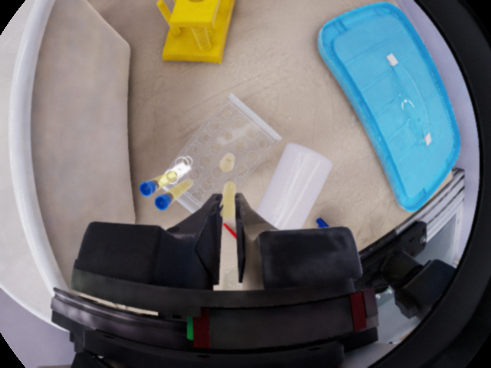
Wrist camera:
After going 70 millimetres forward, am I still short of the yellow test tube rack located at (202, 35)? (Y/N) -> Y
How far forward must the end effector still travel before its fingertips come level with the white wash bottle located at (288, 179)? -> 36 millimetres ahead.
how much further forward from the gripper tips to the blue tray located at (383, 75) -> About 164 millimetres.
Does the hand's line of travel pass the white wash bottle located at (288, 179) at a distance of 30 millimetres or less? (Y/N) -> N
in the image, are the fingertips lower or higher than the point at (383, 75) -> The fingertips are lower in the image.
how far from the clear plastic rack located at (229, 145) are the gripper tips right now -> 75 millimetres in a straight line.
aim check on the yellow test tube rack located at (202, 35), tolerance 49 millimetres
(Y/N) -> N
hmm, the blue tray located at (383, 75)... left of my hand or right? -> From what I can see, right.
